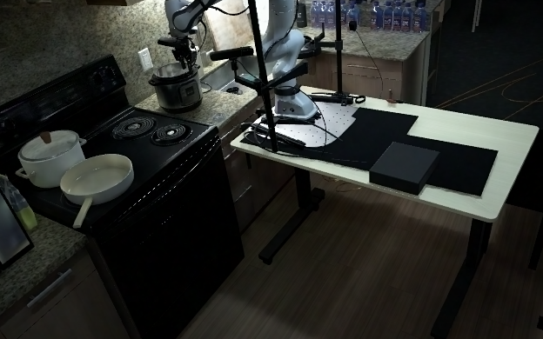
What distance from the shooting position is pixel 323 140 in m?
2.098

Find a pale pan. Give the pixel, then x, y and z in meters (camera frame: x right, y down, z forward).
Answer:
(103,182), at (-0.671, 0.054, 1.828)

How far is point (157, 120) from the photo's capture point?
89.01 inches

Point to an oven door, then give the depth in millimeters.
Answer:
(141, 243), 1872 millimeters

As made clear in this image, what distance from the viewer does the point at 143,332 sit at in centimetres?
200.2

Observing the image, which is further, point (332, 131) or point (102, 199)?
point (332, 131)

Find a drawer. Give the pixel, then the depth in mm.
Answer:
[351, 65], 2855 mm

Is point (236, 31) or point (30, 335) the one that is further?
point (236, 31)

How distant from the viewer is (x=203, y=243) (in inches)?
88.27

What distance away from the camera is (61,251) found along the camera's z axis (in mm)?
1631

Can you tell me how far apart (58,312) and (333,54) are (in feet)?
6.912

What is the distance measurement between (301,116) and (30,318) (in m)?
1.410

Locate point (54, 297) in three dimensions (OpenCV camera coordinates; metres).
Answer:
(-0.795, 0.470, 1.681)

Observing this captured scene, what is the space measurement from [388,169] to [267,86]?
56.5 centimetres

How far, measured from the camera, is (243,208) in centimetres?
265.7

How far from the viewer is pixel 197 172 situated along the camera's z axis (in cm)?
208.7

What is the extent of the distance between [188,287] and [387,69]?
5.590ft

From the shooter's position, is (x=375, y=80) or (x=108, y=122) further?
(x=375, y=80)

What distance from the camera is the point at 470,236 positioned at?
221.8 cm

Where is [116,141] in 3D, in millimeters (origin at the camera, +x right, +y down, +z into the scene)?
(-722, -132, 2132)
